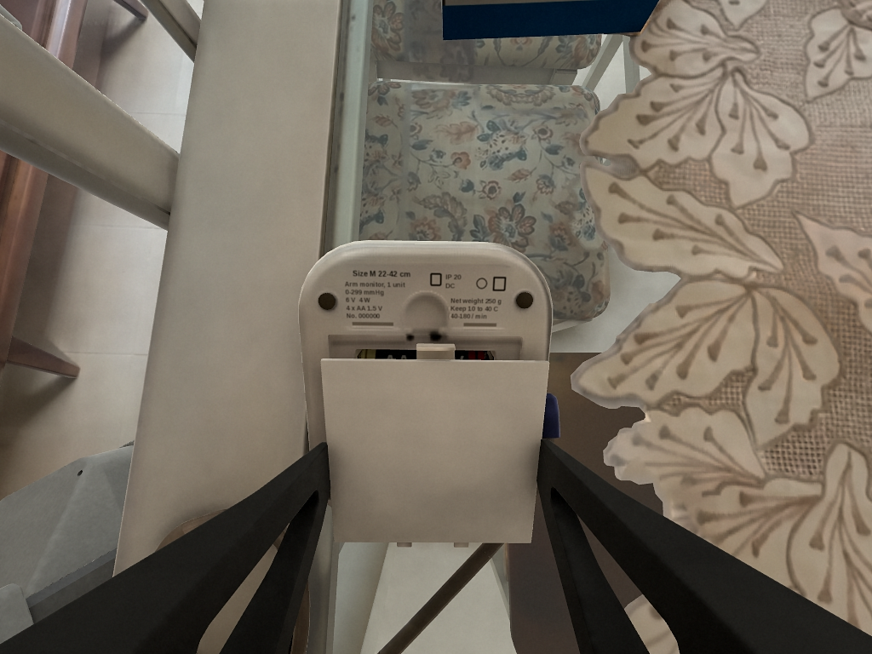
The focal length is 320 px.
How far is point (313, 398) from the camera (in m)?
0.12
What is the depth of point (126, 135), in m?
0.17
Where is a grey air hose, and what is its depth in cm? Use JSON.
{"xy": [439, 604], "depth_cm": 15.7}
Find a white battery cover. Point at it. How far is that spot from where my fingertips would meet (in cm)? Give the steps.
Where the fingertips would meet: at (433, 455), depth ≈ 11.1 cm
White battery cover: at (421, 444), depth ≈ 10.6 cm
Ahead = object depth - fingertip depth = 10.6 - 11.1 = -0.5 cm
Right of the fingertips ≈ -0.4 cm
Down from the fingertips ≈ -0.6 cm
Distance = √(ahead² + right² + down²) = √((-0.5)² + (-0.4)² + (-0.6)²) = 0.9 cm
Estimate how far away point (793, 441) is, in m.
0.17
